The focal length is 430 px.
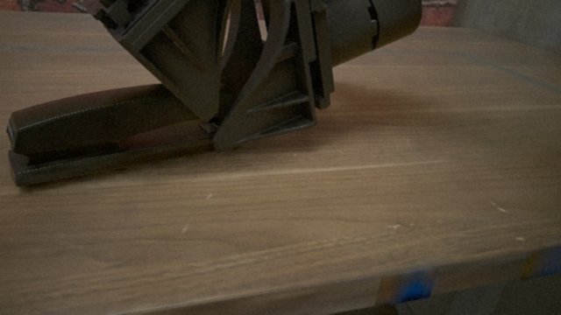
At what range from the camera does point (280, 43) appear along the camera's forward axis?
0.962 feet

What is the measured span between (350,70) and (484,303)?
69.8cm

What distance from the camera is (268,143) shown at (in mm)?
353

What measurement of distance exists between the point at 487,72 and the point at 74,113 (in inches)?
23.24

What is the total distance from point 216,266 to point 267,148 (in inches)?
5.66

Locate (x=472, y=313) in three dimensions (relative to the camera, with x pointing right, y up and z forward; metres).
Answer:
(0.449, -0.367, 1.006)

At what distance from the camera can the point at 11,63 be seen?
0.483 meters

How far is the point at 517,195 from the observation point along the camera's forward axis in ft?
1.021

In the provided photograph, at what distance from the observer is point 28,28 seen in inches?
25.17

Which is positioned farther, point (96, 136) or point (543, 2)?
point (543, 2)

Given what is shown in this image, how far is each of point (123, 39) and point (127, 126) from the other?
0.236ft

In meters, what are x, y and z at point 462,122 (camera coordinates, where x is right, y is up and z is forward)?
(0.185, 0.035, 0.438)

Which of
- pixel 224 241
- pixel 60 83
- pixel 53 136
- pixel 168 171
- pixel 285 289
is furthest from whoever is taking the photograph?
pixel 60 83

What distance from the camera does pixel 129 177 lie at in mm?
287

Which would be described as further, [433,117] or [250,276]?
[433,117]

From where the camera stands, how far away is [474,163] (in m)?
0.354

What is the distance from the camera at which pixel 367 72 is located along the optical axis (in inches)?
23.00
